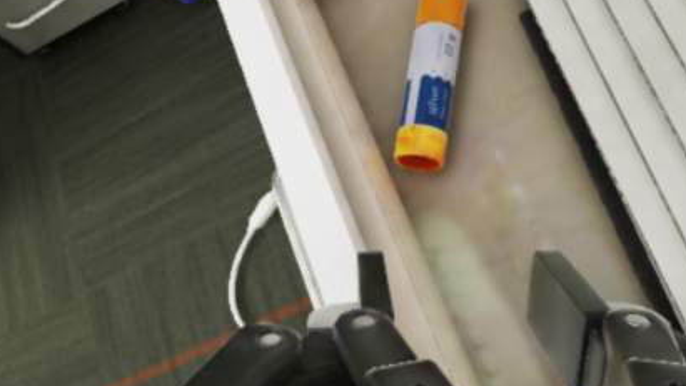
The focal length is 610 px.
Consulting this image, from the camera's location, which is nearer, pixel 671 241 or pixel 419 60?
pixel 671 241

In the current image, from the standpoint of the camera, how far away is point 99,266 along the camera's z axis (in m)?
1.277

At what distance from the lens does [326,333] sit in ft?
0.418

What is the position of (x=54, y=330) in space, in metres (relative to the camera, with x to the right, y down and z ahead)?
(-0.610, 0.289, 1.266)

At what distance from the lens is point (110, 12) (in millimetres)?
1488

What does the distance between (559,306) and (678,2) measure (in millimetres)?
231

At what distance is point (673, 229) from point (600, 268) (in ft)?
0.124

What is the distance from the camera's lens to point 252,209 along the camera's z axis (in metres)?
1.198

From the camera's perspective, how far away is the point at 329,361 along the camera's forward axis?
0.383 ft

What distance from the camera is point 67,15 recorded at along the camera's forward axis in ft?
4.593

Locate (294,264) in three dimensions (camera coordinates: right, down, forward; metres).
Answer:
(-0.091, 0.135, 1.134)

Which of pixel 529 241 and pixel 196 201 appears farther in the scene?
pixel 196 201

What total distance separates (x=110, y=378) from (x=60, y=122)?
621 millimetres

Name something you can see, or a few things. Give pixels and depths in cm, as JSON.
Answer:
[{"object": "glue stick", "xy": [426, 132], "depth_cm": 32.6}]

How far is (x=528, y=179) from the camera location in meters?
0.327

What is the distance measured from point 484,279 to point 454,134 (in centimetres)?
8.5

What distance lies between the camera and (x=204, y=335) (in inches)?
45.28

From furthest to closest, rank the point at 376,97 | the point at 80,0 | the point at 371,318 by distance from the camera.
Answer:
the point at 80,0 > the point at 376,97 > the point at 371,318
